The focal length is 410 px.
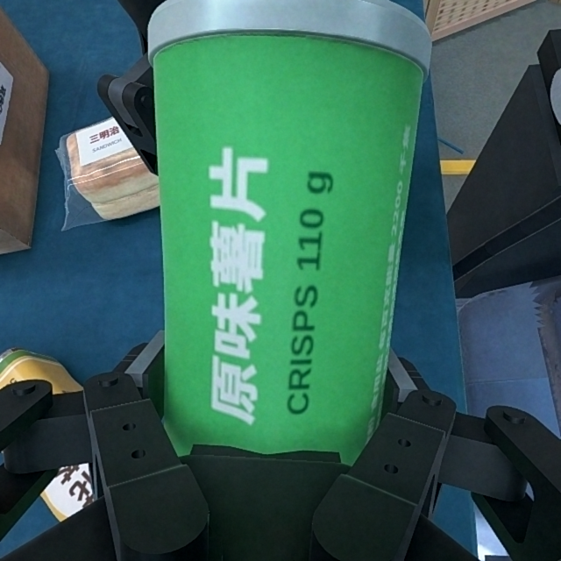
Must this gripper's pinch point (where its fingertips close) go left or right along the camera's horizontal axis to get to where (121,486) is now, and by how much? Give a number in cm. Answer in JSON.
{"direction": "left", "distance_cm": 2.1}

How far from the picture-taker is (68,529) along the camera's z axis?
0.209ft

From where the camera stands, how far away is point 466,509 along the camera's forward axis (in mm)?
285

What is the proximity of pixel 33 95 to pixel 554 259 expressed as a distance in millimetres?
632

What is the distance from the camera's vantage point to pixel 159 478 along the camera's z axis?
0.209 ft

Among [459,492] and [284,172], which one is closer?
[284,172]

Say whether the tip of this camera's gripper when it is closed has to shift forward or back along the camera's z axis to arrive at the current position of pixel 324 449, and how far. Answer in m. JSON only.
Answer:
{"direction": "back", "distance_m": 0.046}

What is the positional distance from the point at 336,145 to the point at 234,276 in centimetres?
3.7

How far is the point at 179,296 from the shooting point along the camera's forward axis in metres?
0.108

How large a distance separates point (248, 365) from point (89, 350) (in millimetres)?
301

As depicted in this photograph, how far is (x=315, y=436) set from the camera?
0.342ft

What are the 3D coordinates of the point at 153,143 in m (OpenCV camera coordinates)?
(-0.059, -0.064, 0.190)

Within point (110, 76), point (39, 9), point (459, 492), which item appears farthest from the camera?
point (39, 9)

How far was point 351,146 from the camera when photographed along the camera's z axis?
0.292ft

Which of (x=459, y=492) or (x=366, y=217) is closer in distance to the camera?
(x=366, y=217)

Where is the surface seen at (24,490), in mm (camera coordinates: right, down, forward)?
(-59, 48, 95)

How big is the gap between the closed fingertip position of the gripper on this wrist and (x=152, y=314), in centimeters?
23.4

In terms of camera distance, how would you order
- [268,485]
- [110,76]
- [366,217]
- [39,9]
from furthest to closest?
[39,9] > [110,76] > [366,217] > [268,485]

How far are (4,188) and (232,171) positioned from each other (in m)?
0.374

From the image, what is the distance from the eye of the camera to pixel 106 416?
0.272 ft

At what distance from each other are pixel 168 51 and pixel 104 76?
107 mm

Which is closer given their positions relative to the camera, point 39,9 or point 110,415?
point 110,415

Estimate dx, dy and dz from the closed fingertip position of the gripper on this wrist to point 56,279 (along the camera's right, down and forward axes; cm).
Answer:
(-20.5, -3.1, 22.8)

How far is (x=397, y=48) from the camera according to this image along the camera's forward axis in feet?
0.287

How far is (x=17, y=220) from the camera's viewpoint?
0.382 m

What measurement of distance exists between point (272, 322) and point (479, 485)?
65mm

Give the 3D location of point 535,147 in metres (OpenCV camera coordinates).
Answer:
(0.249, -0.130, 0.401)
